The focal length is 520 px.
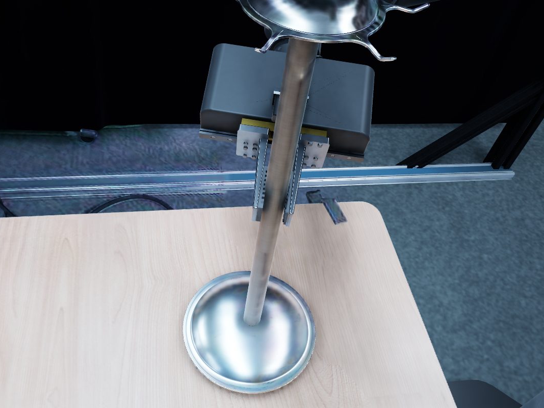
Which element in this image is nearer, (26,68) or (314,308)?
(314,308)

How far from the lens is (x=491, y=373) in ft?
4.183

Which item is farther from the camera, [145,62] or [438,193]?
[438,193]

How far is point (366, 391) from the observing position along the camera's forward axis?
1.840 feet

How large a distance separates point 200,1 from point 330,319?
1053mm

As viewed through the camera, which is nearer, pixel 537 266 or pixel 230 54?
pixel 230 54

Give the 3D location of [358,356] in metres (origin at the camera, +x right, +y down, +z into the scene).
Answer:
(0.096, 0.170, 0.587)

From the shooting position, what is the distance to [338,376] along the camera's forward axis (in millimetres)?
568

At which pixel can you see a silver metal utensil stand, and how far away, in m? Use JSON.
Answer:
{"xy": [254, 341], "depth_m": 0.551}

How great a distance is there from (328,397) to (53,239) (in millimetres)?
375

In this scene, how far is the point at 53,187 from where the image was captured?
4.665ft

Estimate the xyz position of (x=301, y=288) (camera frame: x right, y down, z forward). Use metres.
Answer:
(0.035, 0.103, 0.636)

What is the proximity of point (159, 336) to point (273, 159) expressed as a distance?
28.9 cm

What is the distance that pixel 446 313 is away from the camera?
4.494 ft

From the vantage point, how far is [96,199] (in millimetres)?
1453

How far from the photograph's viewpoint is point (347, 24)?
27.4 centimetres

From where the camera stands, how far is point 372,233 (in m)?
0.708

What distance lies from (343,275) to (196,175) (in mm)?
949
